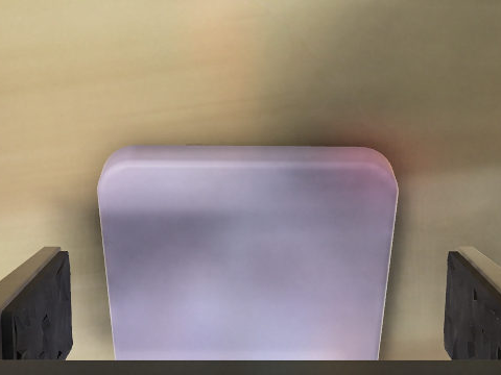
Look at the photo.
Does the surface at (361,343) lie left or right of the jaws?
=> For the surface at (361,343), it's right.
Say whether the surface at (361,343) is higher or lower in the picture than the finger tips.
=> In the picture, the surface at (361,343) appears lower than the finger tips.
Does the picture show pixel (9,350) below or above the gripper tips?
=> In the picture, pixel (9,350) is below the gripper tips.
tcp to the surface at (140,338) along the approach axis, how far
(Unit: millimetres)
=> The surface at (140,338) is 17 mm ahead.
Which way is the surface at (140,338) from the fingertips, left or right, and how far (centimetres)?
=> Probably 3.0 cm to the left.
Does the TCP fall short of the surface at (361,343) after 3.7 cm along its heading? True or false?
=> False.
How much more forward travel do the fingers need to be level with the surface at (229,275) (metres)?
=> Still 0.010 m.
